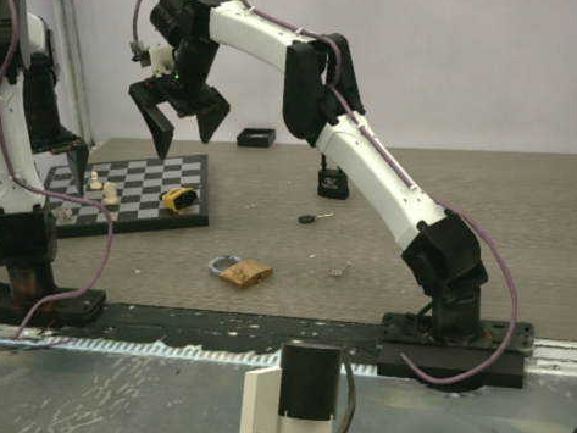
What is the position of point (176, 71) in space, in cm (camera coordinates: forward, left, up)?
(149.3, 17.4, 22.5)

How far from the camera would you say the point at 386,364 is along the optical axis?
1.208m

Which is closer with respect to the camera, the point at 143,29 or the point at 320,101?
the point at 320,101

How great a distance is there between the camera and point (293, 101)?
1284 millimetres

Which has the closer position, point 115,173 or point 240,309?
point 240,309

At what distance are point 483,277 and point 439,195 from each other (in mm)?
512

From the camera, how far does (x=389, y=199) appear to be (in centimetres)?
123.8

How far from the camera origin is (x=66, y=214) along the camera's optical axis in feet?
5.527

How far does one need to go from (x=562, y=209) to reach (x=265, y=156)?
0.619 metres

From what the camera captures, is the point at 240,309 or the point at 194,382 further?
the point at 240,309

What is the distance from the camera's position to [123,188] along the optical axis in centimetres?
179.8

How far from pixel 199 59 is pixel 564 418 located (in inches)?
29.22

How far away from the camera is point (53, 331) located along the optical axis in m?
1.381

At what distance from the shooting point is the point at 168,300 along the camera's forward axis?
1.438 m

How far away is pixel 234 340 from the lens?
1317mm

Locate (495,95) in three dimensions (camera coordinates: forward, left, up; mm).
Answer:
(1923, -414, 241)

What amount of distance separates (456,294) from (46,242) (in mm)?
581
